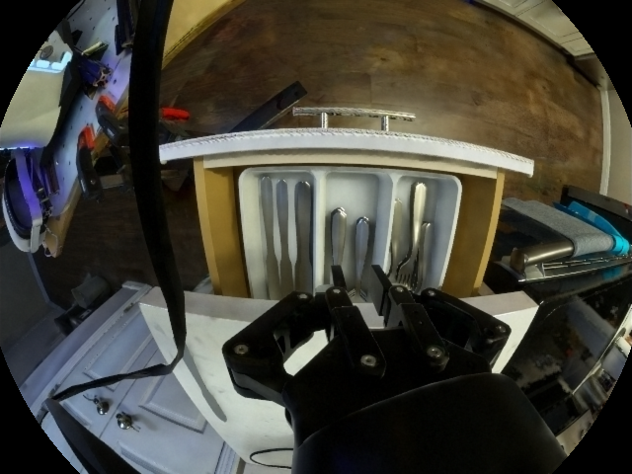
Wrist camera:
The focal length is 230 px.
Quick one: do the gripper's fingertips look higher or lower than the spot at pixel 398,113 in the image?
lower
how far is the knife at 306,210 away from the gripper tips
17.0 centimeters
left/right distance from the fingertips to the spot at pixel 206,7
left by 15.2 centimeters
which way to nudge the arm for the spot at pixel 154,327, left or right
left
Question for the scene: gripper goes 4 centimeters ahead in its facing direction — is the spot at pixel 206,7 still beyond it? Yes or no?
yes
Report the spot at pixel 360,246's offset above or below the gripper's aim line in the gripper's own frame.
down by 2.6 centimeters
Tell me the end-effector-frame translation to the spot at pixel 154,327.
left by 22.4 centimeters, down by 8.9 centimeters and forward by 2.5 centimeters
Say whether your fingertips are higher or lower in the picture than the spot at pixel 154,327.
higher
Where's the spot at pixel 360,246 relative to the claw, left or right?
right
